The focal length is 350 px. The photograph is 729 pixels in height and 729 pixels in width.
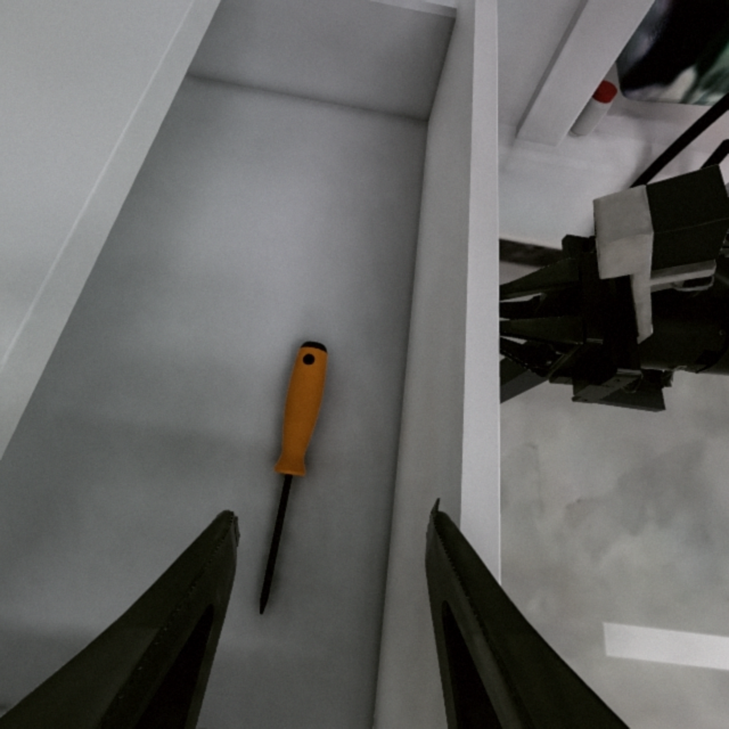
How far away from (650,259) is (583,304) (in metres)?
0.060

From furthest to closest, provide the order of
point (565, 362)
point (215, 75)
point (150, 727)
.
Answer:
point (215, 75) > point (565, 362) > point (150, 727)

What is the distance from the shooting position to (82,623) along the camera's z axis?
211 millimetres

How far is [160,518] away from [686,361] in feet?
1.170

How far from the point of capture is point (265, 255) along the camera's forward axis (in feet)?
1.014

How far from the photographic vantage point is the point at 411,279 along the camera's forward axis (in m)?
0.315

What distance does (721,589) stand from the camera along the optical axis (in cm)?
83.2

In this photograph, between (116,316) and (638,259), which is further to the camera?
(116,316)

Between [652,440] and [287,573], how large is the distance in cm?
109.3

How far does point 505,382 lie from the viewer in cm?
62.2

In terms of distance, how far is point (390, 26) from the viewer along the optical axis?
1.024 ft

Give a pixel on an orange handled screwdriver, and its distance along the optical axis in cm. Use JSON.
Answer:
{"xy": [295, 442], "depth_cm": 23.7}

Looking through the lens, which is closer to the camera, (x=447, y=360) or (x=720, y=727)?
(x=447, y=360)

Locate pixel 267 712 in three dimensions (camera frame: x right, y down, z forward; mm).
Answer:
(-57, 205, 205)

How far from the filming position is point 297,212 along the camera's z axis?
12.91 inches

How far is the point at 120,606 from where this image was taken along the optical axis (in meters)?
0.215

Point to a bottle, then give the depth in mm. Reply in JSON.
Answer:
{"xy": [603, 105], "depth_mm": 678}

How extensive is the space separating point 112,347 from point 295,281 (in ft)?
0.494

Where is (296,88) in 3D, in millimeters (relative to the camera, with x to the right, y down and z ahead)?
(-72, -294, 371)
